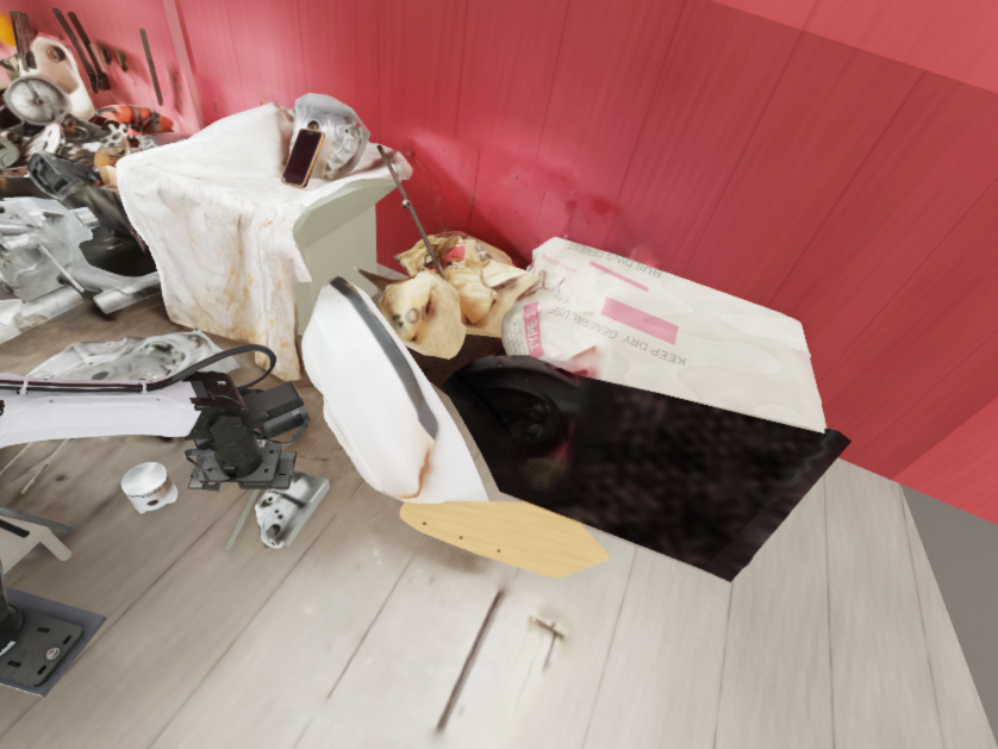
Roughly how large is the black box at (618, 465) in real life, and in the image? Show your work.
Actual size ~ 64.8 cm
Edge pixels: (468, 429), (792, 508)
Size in the image = sqrt((792 - 468)**2 + (508 - 429)**2) = 333 px
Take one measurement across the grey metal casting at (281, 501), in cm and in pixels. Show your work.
Actual size ~ 9.5 cm
Edge pixels: (266, 491), (307, 520)
Size in the image = sqrt((307 - 266)**2 + (520 - 491)**2) = 50 px
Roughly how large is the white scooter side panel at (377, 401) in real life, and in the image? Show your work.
Actual size ~ 45.3 cm
Edge pixels: (315, 305), (442, 502)
Size in the image = sqrt((442 - 315)**2 + (502 - 305)**2) = 234 px
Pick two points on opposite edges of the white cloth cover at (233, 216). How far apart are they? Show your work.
Actual size ~ 58.9 cm
Edge pixels: (185, 326), (283, 106)
Size in the image = sqrt((283 - 185)**2 + (326 - 106)**2) = 241 px
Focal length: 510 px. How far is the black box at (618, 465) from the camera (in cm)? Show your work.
Distance from the camera = focal length * actual size / size in the image = 510 * 64.8 / 333 = 99.2 cm
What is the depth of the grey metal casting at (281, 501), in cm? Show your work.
Distance from the camera = focal length * actual size / size in the image = 510 * 9.5 / 50 = 96.9 cm
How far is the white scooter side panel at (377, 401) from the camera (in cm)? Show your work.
Distance from the camera = focal length * actual size / size in the image = 510 * 45.3 / 234 = 98.7 cm
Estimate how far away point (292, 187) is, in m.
1.153
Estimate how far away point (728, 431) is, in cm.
105.8
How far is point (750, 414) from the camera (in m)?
1.074
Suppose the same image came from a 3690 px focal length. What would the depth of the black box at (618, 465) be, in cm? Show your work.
Distance from the camera = focal length * actual size / size in the image = 3690 * 64.8 / 333 = 718.1 cm
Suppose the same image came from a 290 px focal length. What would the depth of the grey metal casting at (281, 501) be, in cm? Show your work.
Distance from the camera = focal length * actual size / size in the image = 290 * 9.5 / 50 = 55.1 cm
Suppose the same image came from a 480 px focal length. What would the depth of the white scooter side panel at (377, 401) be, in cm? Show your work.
Distance from the camera = focal length * actual size / size in the image = 480 * 45.3 / 234 = 92.9 cm
